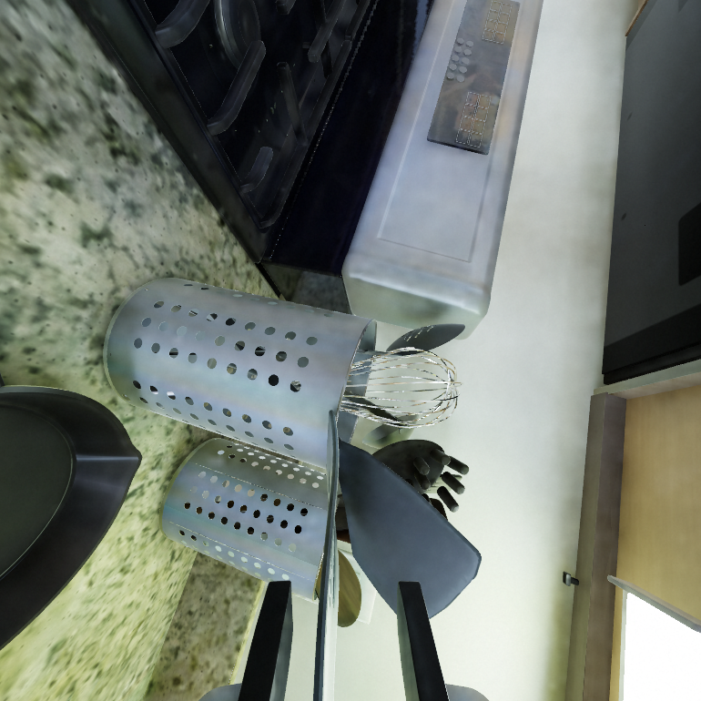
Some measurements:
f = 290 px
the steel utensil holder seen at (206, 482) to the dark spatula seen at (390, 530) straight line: 8.3 in
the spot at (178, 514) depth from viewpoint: 11.4 in
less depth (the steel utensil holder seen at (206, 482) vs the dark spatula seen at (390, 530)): The dark spatula
